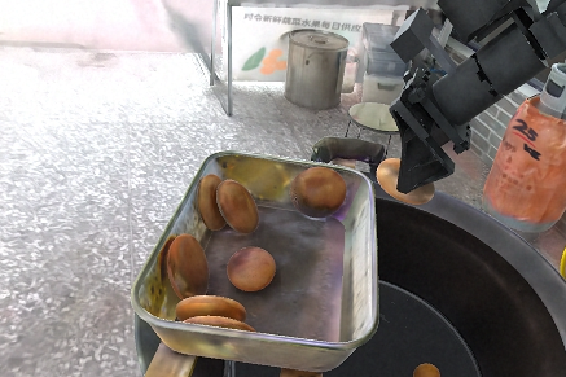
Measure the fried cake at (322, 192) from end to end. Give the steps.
True span ≈ 8.5 cm
Endpoints: (290, 192), (347, 192)
Span in the image = 347 - 290 = 57 px
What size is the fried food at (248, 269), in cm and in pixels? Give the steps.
True span ≈ 6.2 cm
Endpoints: (230, 279), (273, 258)
Span in the image = sqrt((273 - 230)^2 + (279 - 258)^2) = 48 px
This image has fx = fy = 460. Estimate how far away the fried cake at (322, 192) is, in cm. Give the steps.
Depth = focal length * true span / span in the image = 460 * 8.5 / 57 = 68.6 cm
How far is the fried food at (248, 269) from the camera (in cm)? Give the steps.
Depth = focal length * true span / span in the image = 460 * 6.2 / 48 = 59.4 cm
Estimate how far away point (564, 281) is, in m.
0.70
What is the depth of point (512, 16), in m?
0.44
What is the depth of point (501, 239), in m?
0.79
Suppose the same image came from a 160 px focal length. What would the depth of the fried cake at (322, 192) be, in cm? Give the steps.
Depth = focal length * true span / span in the image = 160 * 8.5 / 57 = 23.9 cm
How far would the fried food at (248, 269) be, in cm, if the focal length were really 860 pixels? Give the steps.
Depth = focal length * true span / span in the image = 860 * 6.2 / 48 = 111.1 cm
